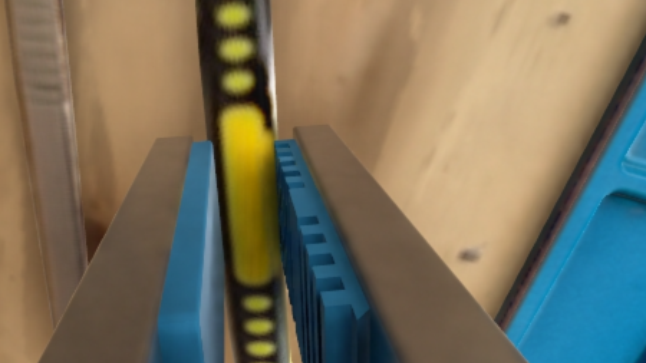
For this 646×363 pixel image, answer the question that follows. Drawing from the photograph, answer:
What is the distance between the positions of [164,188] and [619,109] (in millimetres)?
83

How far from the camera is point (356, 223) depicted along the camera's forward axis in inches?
1.99

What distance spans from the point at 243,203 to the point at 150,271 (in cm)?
4.0

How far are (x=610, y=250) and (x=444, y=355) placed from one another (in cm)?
9.6

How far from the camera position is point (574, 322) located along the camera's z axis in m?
0.12

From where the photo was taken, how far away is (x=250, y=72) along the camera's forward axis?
0.244 ft

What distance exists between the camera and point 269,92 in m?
0.08

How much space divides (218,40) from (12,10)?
0.166ft

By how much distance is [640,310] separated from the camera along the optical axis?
0.12 metres

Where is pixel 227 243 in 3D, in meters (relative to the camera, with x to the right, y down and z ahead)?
(-0.016, 0.010, 0.085)

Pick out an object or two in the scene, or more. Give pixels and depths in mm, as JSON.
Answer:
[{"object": "scalpel handle", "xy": [62, 208], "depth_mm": 110}]

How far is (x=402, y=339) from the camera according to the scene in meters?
0.04

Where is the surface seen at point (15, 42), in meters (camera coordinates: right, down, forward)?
(-0.060, -0.027, 0.096)

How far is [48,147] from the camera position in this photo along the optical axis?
0.343 ft

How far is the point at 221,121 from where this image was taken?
77 millimetres
